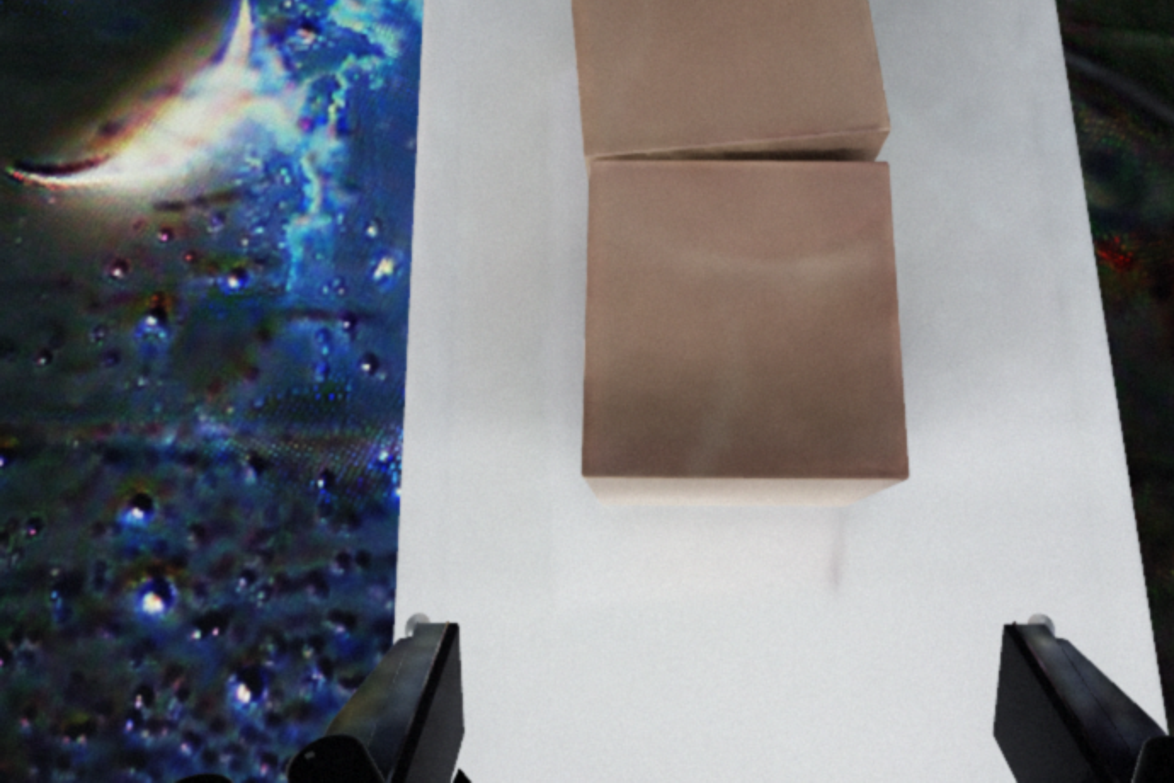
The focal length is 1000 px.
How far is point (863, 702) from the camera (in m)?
0.217
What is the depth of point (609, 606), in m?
0.222
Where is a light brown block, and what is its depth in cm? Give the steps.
Pixel: (744, 291)
Edges: (745, 505), (747, 160)
Size in pixels = √((747 - 745)² + (505 - 160)²) = 345 px
Physical size ≈ 6.8 cm
Distance = focal length · physical size / size in pixels = 1000 · 6.8 / 345 = 19.7 cm
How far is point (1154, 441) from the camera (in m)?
0.429
